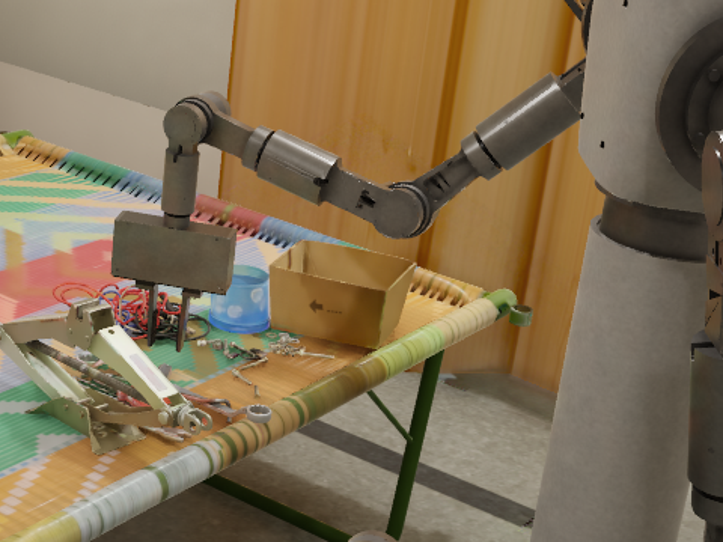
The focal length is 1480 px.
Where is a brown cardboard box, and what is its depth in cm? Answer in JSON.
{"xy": [327, 285], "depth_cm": 223.4}
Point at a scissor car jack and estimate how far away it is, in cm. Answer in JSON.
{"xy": [79, 402], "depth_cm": 194.9}
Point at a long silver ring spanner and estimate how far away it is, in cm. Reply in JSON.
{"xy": [262, 410], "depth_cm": 196.1}
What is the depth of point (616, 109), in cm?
142.7
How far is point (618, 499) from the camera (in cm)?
158.2
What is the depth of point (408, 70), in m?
3.10
